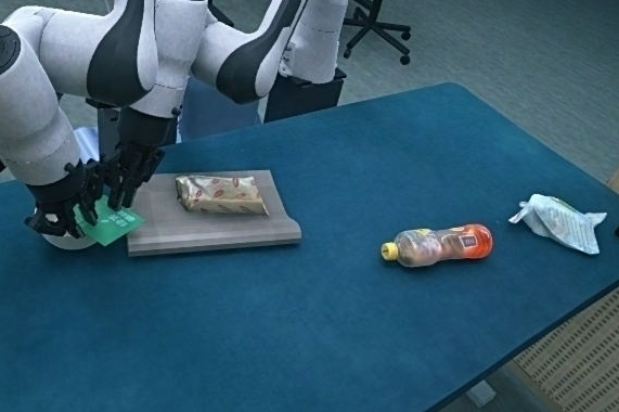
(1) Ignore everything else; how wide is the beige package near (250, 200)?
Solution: 0.066 m.
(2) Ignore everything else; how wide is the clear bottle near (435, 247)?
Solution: 0.055 m.
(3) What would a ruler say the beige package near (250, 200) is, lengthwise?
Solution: 0.156 m.
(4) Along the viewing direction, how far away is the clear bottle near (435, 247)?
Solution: 0.994 m.
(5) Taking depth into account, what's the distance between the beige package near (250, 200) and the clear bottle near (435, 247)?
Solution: 0.344 m.
